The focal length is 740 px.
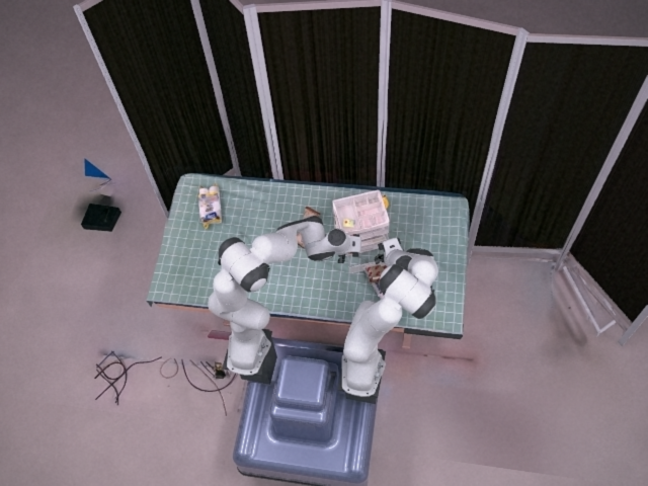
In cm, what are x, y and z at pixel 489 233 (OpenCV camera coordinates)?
(86.4, -5.0, 385.9)

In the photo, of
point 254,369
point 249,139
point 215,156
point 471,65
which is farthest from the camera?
point 215,156

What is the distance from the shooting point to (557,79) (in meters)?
2.83

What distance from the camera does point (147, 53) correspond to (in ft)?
10.55

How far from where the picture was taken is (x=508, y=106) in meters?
2.98

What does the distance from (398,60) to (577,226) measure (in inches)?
53.02

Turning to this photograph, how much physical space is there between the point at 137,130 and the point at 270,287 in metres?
0.99

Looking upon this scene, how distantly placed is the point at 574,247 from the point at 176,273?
6.632 ft

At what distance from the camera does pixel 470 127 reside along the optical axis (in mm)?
3204

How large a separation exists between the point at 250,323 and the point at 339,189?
97.9 centimetres

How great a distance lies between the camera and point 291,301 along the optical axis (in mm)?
3292

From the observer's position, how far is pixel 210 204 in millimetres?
3507

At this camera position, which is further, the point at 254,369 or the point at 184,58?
the point at 184,58

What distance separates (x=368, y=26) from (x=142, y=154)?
1.37m

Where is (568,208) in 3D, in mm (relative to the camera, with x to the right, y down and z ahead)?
(1187, -170, 3588)

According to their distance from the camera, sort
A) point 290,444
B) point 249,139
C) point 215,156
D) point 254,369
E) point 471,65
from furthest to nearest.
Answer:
point 215,156, point 249,139, point 290,444, point 254,369, point 471,65

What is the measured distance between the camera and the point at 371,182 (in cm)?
383.0

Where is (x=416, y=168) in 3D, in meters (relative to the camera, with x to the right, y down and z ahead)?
(0.452, -0.363, 3.603)

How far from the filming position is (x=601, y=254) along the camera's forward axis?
3628mm

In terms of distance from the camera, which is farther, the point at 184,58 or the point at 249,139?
the point at 249,139

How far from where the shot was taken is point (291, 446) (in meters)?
3.33

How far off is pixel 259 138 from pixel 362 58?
0.76 meters
